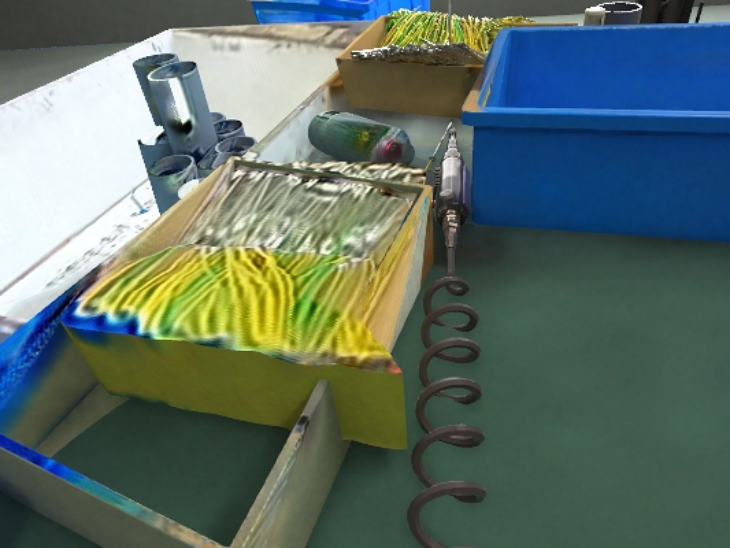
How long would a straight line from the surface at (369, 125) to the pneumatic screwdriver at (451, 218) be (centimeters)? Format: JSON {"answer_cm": 18.8}
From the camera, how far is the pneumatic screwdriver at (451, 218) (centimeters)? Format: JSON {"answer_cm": 59.6}
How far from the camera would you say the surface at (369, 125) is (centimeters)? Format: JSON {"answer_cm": 69.2}
